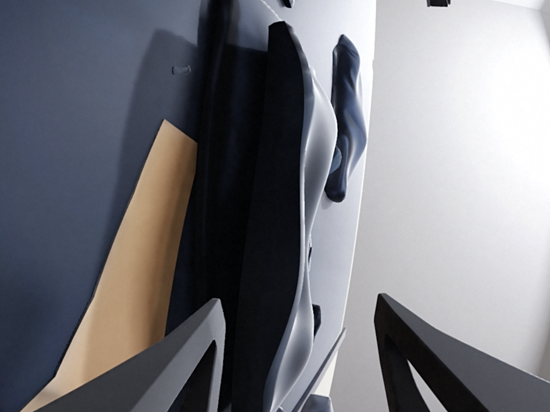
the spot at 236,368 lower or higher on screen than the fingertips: lower
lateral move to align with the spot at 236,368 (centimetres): 3 to the left
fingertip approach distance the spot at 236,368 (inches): 1
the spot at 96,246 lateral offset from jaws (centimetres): 8 to the left
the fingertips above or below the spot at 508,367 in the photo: above
